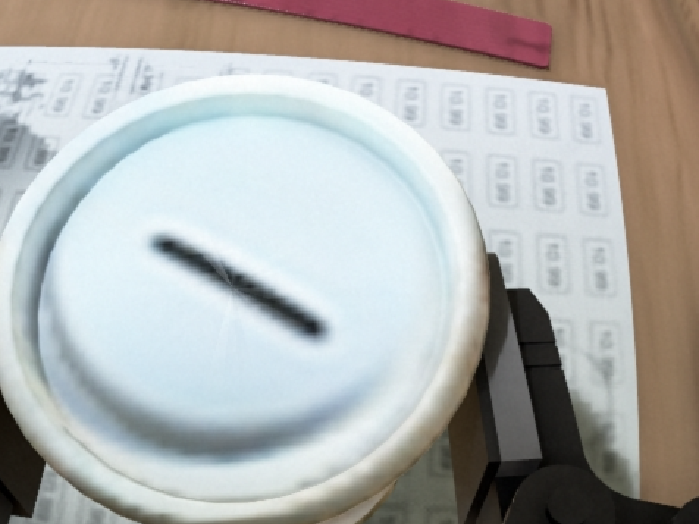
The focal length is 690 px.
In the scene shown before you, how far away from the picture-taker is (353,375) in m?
0.085

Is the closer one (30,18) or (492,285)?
(492,285)

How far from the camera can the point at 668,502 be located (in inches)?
7.30

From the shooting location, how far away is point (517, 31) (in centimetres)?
25.6

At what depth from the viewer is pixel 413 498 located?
0.607 feet

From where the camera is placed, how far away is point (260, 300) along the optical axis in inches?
3.52

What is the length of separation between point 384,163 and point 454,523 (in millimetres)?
123

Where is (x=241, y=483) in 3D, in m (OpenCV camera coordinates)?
(-0.013, 0.027, 0.079)

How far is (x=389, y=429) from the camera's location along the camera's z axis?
82 mm

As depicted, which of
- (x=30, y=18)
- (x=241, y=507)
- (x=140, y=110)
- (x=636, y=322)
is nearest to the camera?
(x=241, y=507)

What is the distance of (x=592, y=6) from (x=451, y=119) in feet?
0.309

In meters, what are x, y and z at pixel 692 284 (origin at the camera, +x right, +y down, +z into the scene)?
(0.116, 0.009, 0.216)

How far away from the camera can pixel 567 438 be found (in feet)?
0.275

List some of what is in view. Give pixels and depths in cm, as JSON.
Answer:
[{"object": "coin tube", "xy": [341, 325], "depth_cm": 8.8}, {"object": "pink ruler", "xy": [353, 6], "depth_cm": 25.9}]

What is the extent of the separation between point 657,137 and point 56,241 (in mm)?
221

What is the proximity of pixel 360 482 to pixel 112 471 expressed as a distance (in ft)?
0.095

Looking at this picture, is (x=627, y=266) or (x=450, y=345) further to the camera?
(x=627, y=266)

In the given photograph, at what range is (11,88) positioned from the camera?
0.241 meters
